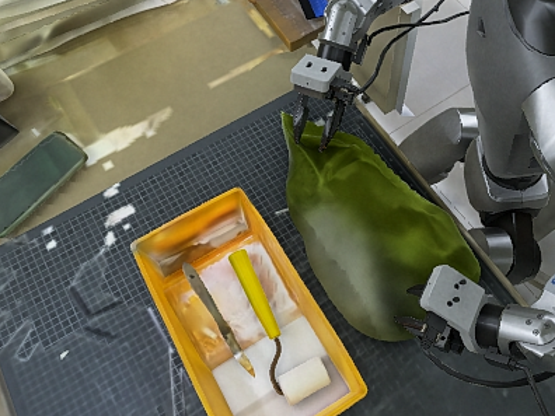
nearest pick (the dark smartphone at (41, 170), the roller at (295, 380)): the roller
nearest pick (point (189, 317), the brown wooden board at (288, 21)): point (189, 317)
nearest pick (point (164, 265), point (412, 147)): point (164, 265)
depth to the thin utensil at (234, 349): 63.0 centimetres
